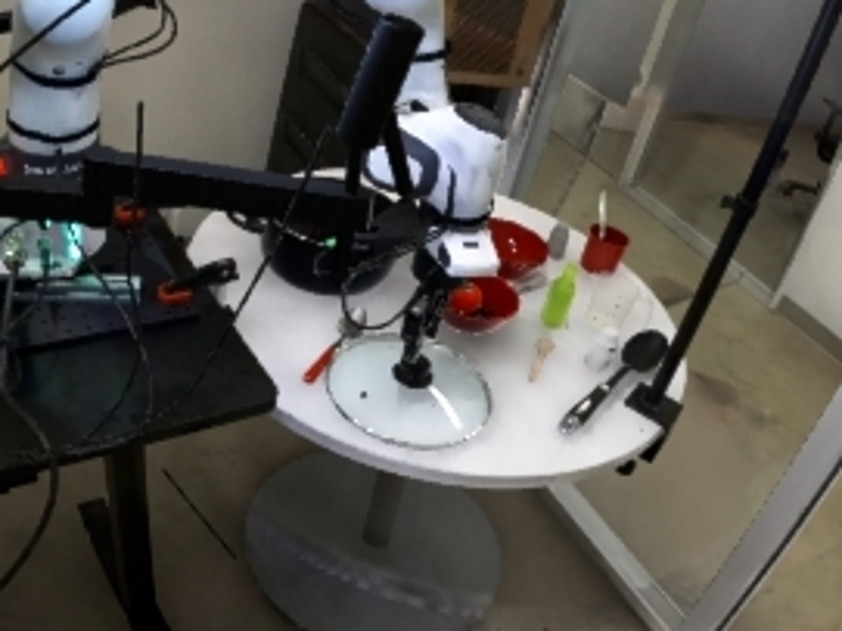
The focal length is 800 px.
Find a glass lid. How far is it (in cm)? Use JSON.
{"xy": [396, 390], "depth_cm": 109.3}
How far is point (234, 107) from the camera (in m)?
2.279
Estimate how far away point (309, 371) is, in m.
1.098
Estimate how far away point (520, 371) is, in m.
1.268
